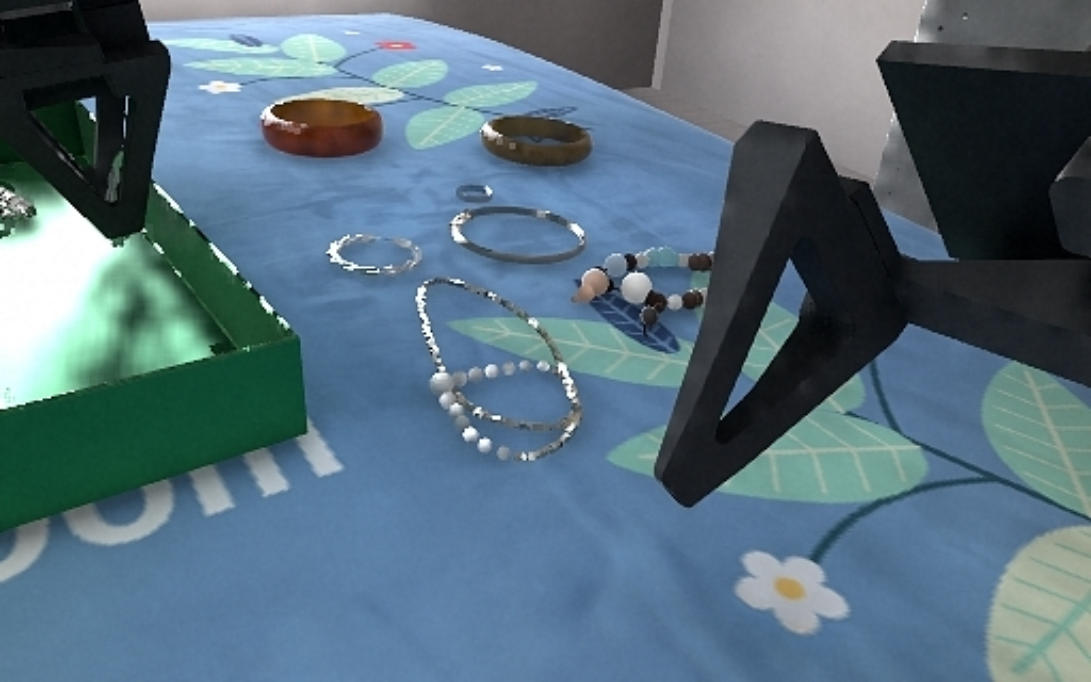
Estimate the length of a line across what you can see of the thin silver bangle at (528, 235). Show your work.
Physical size ≈ 7.0 cm
Endpoints: (451, 235), (585, 235)
Apparent size = 585 - 451 = 134 px
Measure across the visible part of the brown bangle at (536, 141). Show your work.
Physical size ≈ 7.2 cm
Endpoints: (479, 136), (591, 146)
Apparent size = sqrt((591 - 479)^2 + (146 - 136)^2) = 112 px
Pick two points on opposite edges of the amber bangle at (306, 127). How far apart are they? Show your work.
Physical size ≈ 7.2 cm
Endpoints: (259, 127), (383, 127)
Apparent size = 383 - 259 = 124 px
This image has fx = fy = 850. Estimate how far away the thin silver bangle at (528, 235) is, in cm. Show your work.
Distance from the camera = focal length * physical size / apparent size = 850 * 7.0 / 134 = 44.4 cm
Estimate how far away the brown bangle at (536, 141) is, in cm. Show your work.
Distance from the camera = focal length * physical size / apparent size = 850 * 7.2 / 112 = 54.6 cm
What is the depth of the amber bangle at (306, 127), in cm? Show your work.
Distance from the camera = focal length * physical size / apparent size = 850 * 7.2 / 124 = 49.4 cm
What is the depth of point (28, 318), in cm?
31.0
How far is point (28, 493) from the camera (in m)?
0.22
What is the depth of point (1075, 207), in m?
0.14
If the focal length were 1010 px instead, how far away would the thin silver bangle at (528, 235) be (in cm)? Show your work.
Distance from the camera = focal length * physical size / apparent size = 1010 * 7.0 / 134 = 52.8 cm
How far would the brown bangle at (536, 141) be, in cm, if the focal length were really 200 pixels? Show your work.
Distance from the camera = focal length * physical size / apparent size = 200 * 7.2 / 112 = 12.9 cm
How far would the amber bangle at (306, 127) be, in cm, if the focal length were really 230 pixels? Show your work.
Distance from the camera = focal length * physical size / apparent size = 230 * 7.2 / 124 = 13.4 cm
